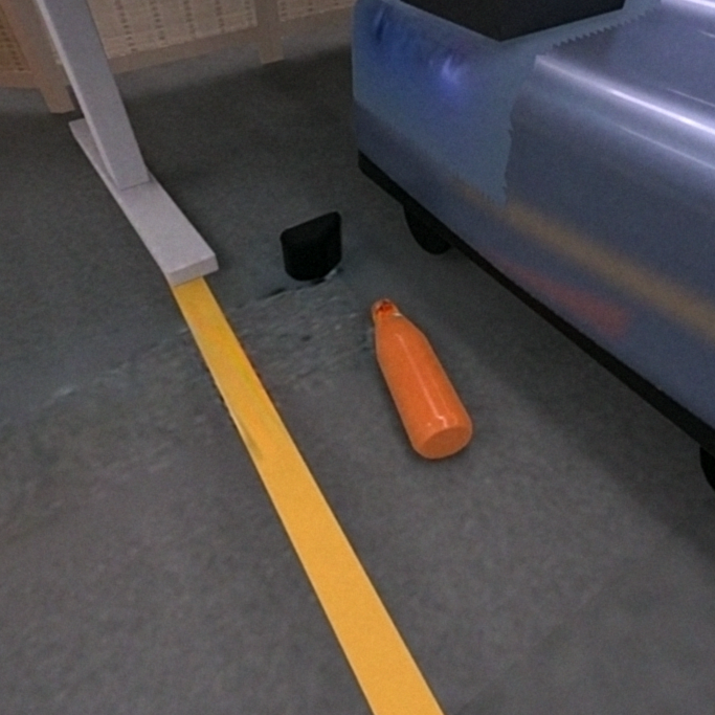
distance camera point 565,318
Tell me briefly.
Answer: Around 47.4 centimetres.
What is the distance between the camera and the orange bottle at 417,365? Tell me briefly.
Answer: I'd say 52.2 centimetres.
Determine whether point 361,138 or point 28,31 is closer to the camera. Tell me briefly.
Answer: Point 361,138 is closer to the camera.
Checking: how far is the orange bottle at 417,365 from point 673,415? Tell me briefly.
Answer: Estimated: 22.6 centimetres.
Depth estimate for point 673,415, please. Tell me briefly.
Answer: Its depth is about 42.2 centimetres.
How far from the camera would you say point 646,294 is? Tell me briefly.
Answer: 38.7 centimetres.
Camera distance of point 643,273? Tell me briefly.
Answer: It's about 38.2 centimetres away.
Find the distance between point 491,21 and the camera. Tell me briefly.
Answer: Depth: 41.4 centimetres.
